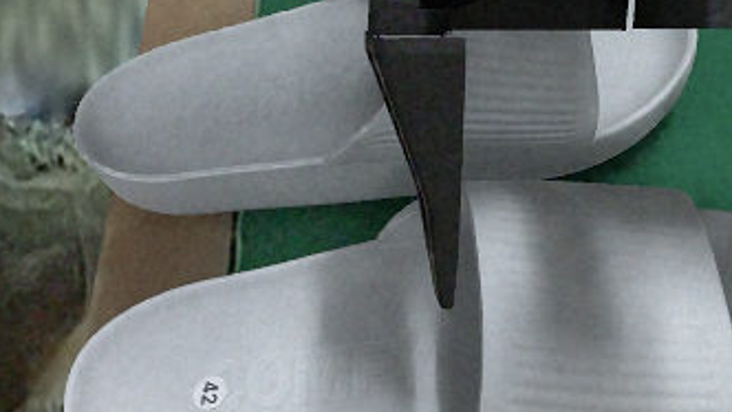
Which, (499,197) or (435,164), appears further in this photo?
(499,197)

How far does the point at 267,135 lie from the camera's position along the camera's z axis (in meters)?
0.370

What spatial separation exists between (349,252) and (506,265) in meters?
0.085

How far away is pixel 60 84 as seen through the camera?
739 millimetres

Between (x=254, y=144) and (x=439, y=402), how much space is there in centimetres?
14.5

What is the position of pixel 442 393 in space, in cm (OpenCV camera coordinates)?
(2.5, 6.2, 28.2)

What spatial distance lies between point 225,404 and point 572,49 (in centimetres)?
17.9

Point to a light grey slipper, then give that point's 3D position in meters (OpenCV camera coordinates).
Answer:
(501,406), at (0.036, 0.054, 0.227)

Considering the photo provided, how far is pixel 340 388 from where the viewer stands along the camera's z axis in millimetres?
291

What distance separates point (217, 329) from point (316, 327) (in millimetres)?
39

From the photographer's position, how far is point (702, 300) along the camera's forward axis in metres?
0.247

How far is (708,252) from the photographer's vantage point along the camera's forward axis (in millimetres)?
259

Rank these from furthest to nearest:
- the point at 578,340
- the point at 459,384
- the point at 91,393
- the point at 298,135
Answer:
the point at 298,135, the point at 91,393, the point at 459,384, the point at 578,340

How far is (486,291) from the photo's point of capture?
236 millimetres

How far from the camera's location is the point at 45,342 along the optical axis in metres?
0.607

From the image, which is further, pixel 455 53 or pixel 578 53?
pixel 578 53

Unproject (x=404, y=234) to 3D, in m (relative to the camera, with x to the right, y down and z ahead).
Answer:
(0.014, 0.010, 0.309)

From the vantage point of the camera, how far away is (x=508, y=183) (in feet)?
0.910
